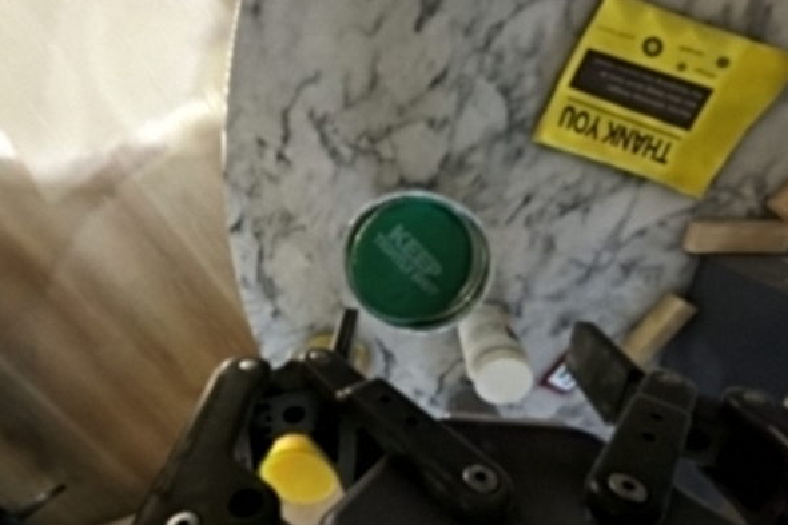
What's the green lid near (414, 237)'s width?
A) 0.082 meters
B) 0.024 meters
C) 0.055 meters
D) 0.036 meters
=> A) 0.082 meters
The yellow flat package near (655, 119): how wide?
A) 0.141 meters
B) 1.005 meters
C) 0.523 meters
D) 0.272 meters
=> A) 0.141 meters
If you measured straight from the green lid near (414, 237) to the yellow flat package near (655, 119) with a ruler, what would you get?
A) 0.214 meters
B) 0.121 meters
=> A) 0.214 meters
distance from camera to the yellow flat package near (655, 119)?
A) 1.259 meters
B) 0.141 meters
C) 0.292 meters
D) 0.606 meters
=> C) 0.292 meters
